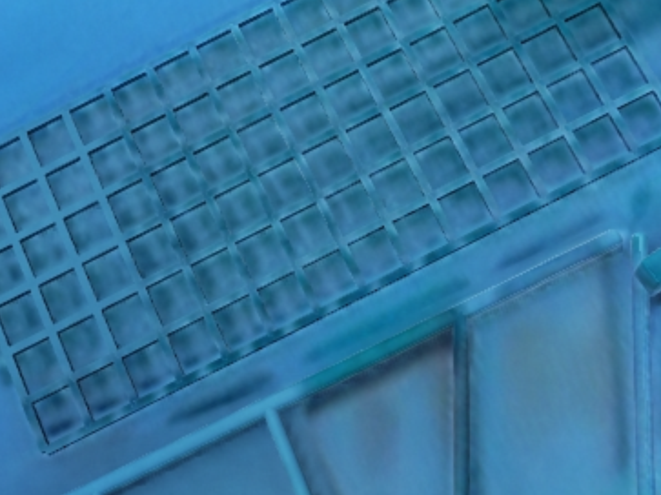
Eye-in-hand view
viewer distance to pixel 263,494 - 5.9 inches.
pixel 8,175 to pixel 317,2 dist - 2.5 inches.
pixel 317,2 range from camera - 6.9 inches.
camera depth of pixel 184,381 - 6.1 inches.
